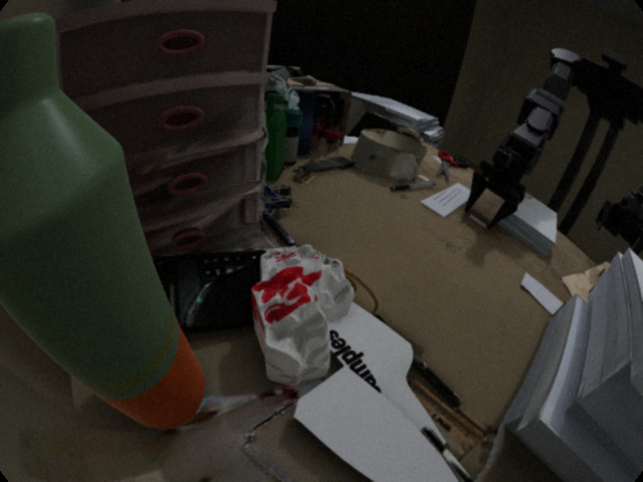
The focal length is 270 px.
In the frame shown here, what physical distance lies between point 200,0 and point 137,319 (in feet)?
0.764

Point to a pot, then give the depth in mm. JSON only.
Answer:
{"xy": [393, 146], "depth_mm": 630}

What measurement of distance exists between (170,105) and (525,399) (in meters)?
0.437

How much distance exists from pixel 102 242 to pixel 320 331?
0.511 feet

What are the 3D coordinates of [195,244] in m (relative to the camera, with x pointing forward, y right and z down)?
(0.288, -0.144, 0.004)

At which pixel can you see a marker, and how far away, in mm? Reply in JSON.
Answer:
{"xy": [455, 468], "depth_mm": 144}

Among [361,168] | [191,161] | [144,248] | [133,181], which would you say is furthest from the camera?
[361,168]

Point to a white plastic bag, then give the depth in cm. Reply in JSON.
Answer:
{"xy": [298, 312], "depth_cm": 18.6}

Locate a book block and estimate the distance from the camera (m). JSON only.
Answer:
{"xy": [599, 328], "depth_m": 0.151}

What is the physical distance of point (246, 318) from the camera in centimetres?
23.2

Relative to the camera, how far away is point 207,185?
0.270 m

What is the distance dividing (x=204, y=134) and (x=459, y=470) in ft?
1.229

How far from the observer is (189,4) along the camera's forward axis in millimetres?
140

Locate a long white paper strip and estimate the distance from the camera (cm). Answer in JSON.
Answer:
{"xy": [451, 197], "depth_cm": 52.1}

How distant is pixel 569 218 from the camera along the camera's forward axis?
76.3cm

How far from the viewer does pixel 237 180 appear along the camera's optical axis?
0.290m

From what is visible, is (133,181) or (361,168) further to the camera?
(361,168)

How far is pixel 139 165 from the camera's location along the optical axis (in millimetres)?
202

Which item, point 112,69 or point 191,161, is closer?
point 112,69

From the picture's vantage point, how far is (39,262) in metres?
0.048

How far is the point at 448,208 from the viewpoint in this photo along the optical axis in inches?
18.89

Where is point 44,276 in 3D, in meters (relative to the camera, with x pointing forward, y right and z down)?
(0.051, -0.083, 0.011)
